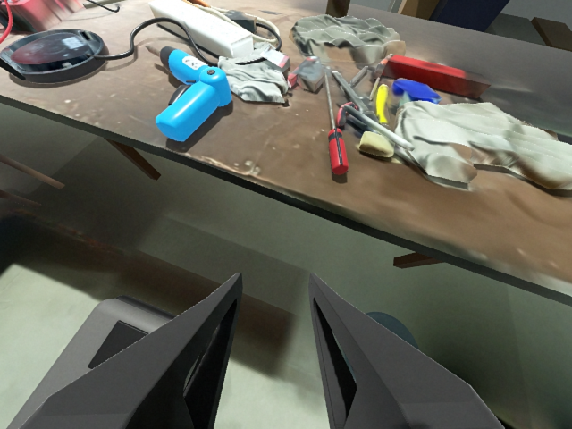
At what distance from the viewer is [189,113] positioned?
229 mm

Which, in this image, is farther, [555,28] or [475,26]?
[555,28]

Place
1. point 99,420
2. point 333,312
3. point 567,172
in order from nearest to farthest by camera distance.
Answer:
point 99,420 → point 333,312 → point 567,172

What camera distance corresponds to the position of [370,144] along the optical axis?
0.806 ft

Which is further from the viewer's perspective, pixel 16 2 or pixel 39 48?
pixel 16 2

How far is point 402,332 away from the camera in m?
0.780

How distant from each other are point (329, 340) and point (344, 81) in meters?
0.409

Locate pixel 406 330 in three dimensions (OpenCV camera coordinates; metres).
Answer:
(0.551, 0.531, 0.760)

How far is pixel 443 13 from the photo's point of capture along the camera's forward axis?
759mm

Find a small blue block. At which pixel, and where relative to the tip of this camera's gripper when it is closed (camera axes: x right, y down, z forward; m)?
(411,92), offset (0.232, -0.261, 0.189)

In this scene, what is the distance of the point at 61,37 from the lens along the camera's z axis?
0.311 m

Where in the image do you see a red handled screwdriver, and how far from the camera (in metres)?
[336,144], 0.232 metres

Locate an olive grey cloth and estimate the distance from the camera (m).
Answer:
(343, 37), 0.358 m

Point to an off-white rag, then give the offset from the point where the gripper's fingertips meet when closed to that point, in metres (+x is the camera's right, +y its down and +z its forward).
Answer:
[480, 136], offset (0.295, -0.159, 0.139)

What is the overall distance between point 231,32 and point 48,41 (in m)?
0.329

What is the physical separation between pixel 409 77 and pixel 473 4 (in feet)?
3.027

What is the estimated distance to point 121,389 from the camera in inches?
1.33

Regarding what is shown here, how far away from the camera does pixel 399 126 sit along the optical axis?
26.1 centimetres

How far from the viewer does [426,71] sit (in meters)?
0.322

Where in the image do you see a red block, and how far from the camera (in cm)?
(427,75), 32.6 cm

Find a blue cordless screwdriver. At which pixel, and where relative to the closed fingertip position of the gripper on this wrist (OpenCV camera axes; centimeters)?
(174,125), offset (-14.0, -16.0, 11.1)

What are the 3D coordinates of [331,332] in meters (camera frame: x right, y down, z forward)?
(0.023, 0.060, 0.085)

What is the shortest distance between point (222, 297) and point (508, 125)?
0.457 m
